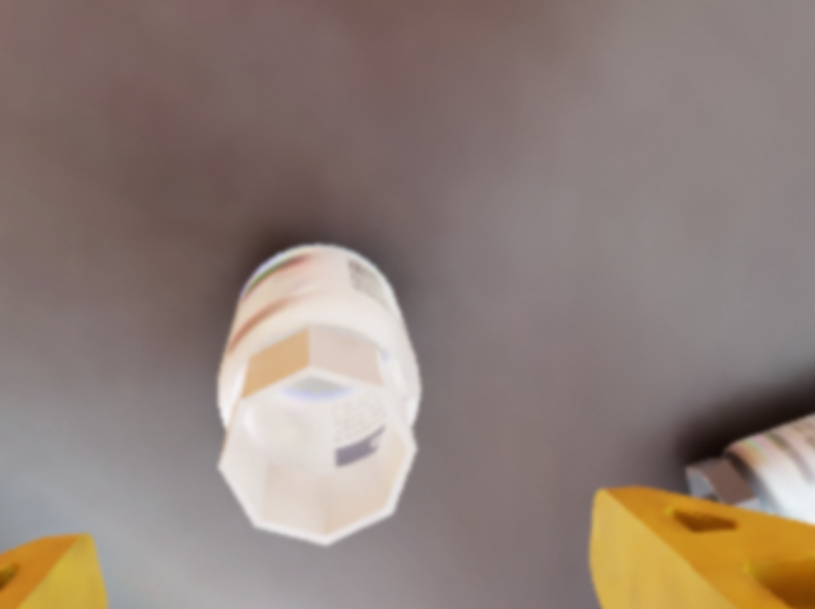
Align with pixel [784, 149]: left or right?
Right
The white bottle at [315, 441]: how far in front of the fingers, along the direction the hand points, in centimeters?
About 5.4 centimeters
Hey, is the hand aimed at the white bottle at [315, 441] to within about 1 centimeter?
No
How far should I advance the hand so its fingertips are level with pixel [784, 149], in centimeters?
About 8.3 centimeters
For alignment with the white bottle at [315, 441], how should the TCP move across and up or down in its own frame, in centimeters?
Left: 0.4 centimeters; down: 2.7 centimeters
